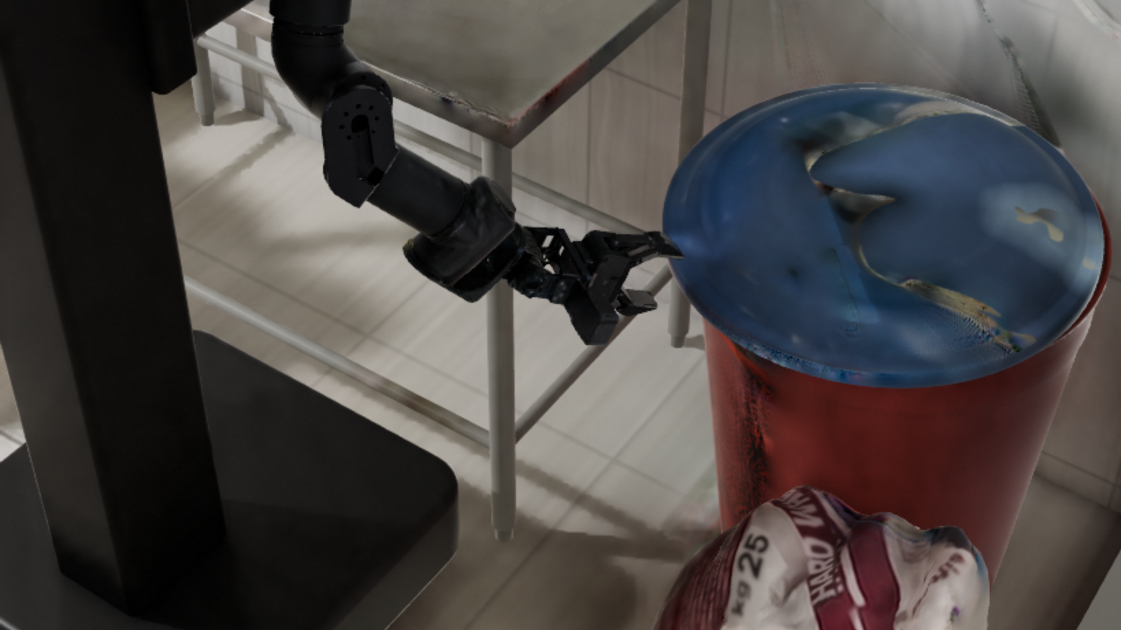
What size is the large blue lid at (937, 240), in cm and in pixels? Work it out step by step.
Actual size ≈ 57.5 cm
Opposite edges: (662, 210), (1103, 259)
Size in pixels = sqrt((1103 - 662)^2 + (259 - 210)^2) = 444 px
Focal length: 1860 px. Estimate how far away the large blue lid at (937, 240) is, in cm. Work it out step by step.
Depth = focal length * actual size / size in pixels = 1860 * 57.5 / 444 = 240.9 cm
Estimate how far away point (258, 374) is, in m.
2.81
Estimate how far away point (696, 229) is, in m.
2.41
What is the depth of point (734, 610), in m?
2.35
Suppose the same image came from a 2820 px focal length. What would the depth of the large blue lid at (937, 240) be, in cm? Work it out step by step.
Depth = focal length * actual size / size in pixels = 2820 * 57.5 / 444 = 365.2 cm
